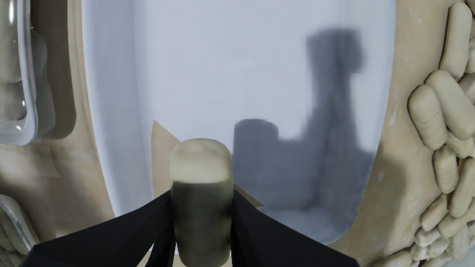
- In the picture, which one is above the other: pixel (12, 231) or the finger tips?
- the finger tips
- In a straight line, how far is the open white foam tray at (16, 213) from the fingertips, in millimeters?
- roughly 196 mm
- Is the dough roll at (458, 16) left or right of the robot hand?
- right
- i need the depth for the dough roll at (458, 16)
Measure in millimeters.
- roughly 118 mm
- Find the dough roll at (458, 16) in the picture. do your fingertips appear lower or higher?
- lower
